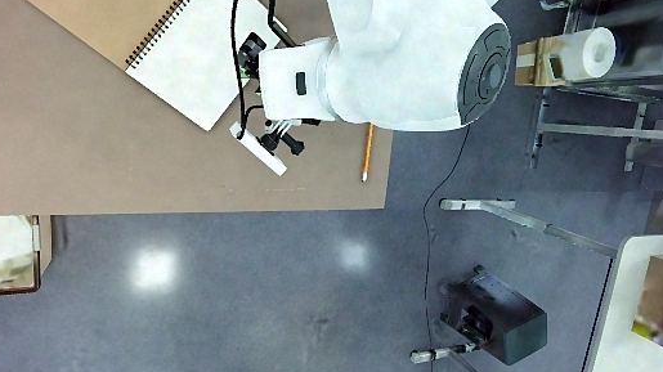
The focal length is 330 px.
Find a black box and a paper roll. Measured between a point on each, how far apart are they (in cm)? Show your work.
Black box: at (488, 327), depth ≈ 166.4 cm
Paper roll: at (590, 57), depth ≈ 156.3 cm
Offset across the image ≈ 139.2 cm
Depth offset = 166.4 − 156.3 = 10.1 cm
Straight-line distance = √(offset across the image² + depth offset²) = √(139.2² + 10.1²) = 139.6 cm
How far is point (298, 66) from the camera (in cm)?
30.1
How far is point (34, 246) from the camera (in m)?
1.095
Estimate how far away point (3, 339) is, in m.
1.266
